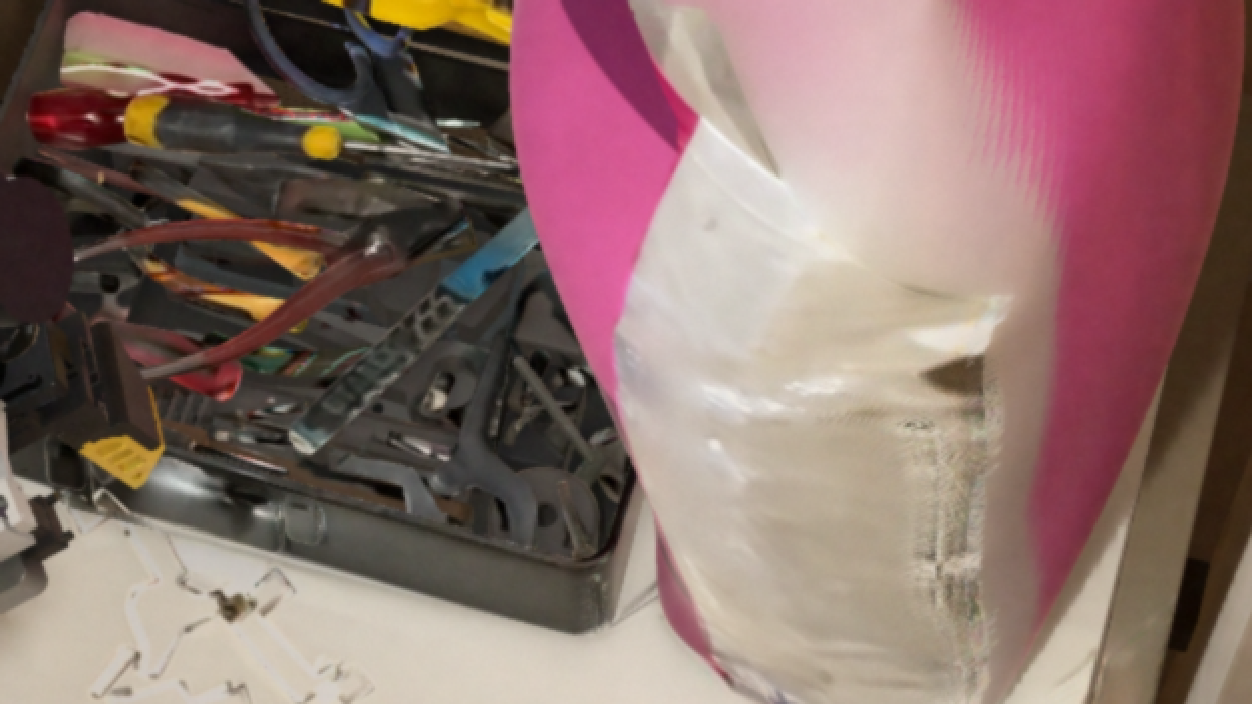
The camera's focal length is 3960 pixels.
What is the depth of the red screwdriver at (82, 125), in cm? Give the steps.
Real size ≈ 3.2 cm
Edges: (82, 88), (82, 150)
Apparent size = 150 - 88 = 62 px
Depth = focal length * real size / apparent size = 3960 * 3.2 / 62 = 204.4 cm
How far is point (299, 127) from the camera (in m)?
1.98
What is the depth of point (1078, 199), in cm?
158.9
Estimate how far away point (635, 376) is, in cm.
165.5
